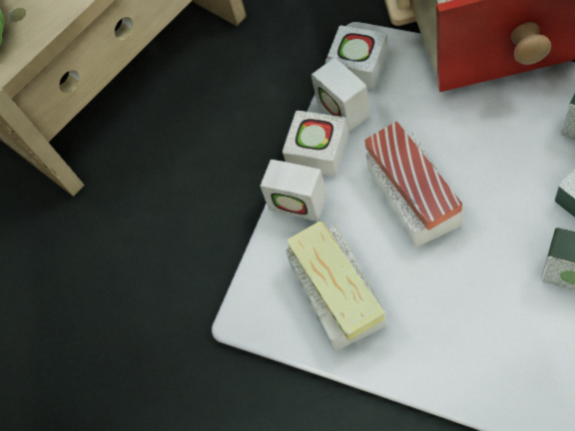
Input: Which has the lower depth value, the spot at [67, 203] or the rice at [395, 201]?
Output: the rice at [395, 201]
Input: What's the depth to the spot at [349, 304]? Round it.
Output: 47 cm
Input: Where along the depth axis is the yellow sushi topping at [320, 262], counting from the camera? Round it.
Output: 49 cm
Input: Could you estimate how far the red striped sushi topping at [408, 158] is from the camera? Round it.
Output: 51 cm
